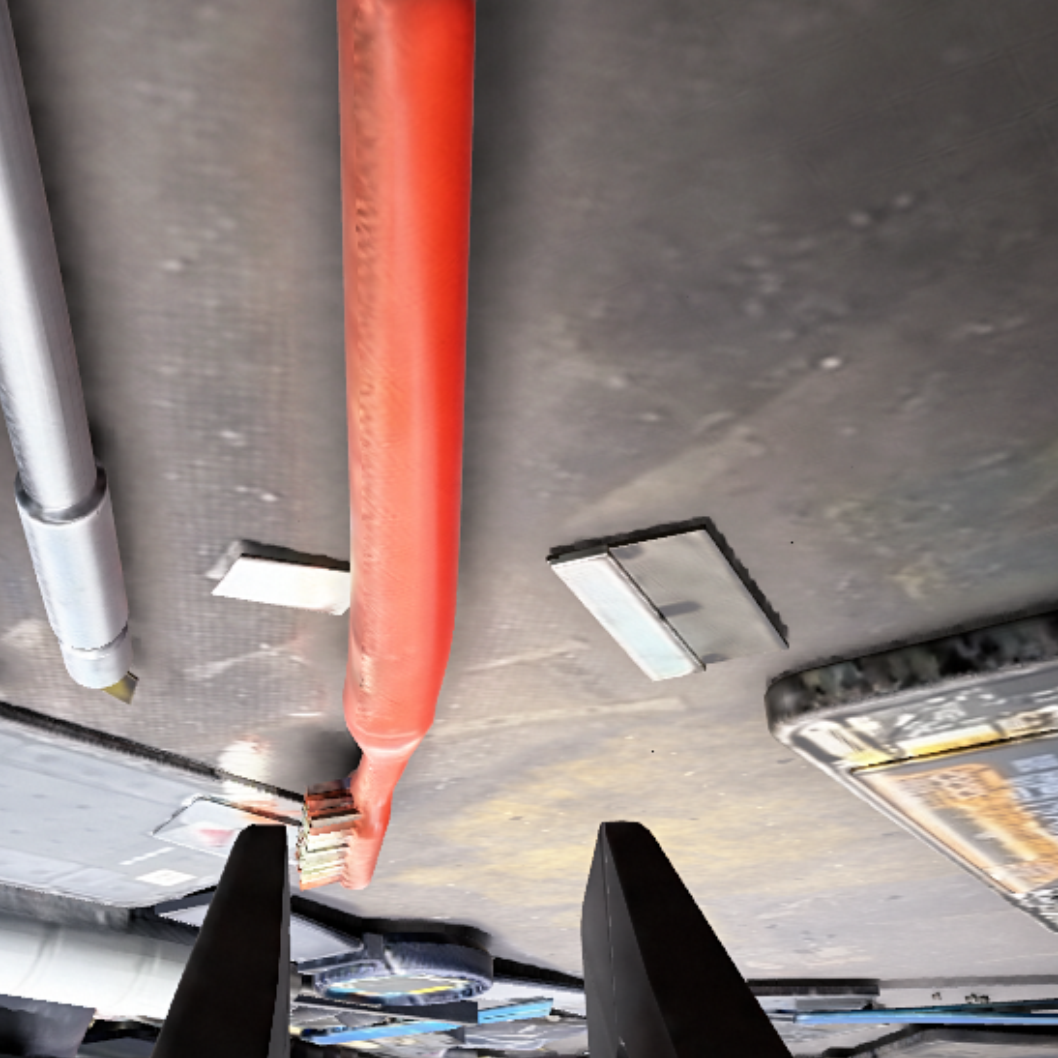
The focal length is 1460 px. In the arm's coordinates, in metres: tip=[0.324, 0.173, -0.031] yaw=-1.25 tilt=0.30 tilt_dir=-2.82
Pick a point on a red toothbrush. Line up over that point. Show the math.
Red toothbrush: at (428, 95)
Going straight down, the gripper lands at: (423, 417)
Error right in the image: about -0.001 m
Error up in the image: about 0.037 m
Image right, in the arm's axes = (cos(yaw), sin(yaw)) = (cos(-1.25), sin(-1.25)) = (0.315, -0.949)
Image up, in the arm's axes = (-sin(yaw), cos(yaw)) = (0.949, 0.315)
Move = error right * image right + error up * image up = -0.001 * (0.315, -0.949) + 0.037 * (0.949, 0.315) = (0.035, 0.013) m
Goal = tip + move = (0.324, 0.173) + (0.035, 0.013) = (0.359, 0.186) m
Distance to move = sqrt(0.035^2 + 0.013^2) = 0.037 m
Already lined up (within 0.02 m)? 0.037 >= 0.02, so no
